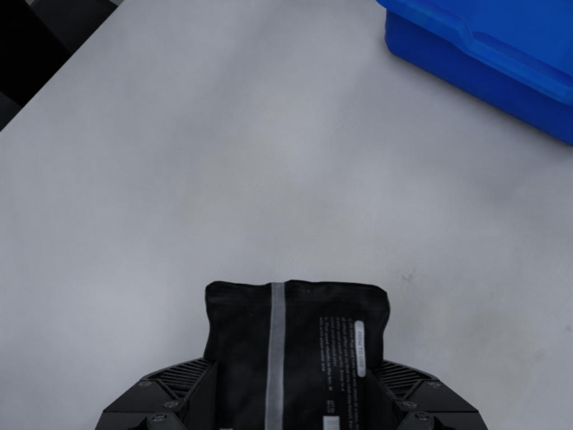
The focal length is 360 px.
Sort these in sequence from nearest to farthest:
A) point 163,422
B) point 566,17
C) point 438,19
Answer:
1. point 163,422
2. point 438,19
3. point 566,17

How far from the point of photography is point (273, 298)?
0.178 meters

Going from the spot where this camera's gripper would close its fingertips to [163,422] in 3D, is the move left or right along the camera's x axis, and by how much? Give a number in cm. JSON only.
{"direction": "left", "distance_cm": 3.5}

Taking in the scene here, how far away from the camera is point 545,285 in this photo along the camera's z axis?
10.74 inches

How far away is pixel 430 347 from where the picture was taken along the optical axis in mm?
264

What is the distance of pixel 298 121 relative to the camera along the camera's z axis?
305 mm

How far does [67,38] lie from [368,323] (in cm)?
106.9

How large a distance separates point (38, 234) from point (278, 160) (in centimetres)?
19.7

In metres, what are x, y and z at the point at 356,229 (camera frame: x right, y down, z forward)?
(0.055, 0.012, 0.284)

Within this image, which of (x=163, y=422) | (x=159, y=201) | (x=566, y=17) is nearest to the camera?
(x=163, y=422)

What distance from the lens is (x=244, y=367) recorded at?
0.163m

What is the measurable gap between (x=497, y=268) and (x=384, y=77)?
180 millimetres

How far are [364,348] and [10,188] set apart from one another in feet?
0.989

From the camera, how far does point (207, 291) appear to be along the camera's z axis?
18.1cm

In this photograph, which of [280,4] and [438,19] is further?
[280,4]

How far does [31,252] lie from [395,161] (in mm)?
297

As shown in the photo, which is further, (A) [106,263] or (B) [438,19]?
(A) [106,263]

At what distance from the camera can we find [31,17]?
63.1 cm

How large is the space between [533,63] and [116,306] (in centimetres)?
33.5

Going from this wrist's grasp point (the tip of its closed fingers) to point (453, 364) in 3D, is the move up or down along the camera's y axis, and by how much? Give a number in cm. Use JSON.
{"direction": "down", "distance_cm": 2.6}

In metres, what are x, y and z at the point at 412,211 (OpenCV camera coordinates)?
(0.099, -0.003, 0.287)

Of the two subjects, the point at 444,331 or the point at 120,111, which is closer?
the point at 444,331

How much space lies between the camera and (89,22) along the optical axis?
3.016 ft

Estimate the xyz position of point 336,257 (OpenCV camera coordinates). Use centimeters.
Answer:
(3.8, 3.2, 27.9)

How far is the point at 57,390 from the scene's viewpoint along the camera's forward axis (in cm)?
25.9

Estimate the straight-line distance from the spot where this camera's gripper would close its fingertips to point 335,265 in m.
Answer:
0.108

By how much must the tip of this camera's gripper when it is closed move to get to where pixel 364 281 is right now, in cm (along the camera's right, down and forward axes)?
(5.8, -3.2, 8.9)
